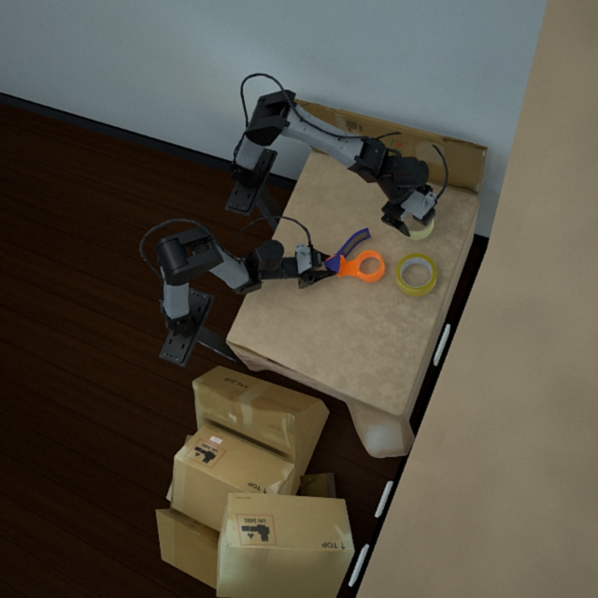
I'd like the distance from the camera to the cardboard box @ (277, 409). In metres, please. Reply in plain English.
Around 1.62 m.
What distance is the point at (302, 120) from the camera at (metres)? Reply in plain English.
About 1.24 m.
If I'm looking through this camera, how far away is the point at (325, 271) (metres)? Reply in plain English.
Somewhere near 1.50 m.
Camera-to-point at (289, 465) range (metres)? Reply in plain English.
Depth: 1.67 m.
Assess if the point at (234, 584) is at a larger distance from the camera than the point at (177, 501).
no
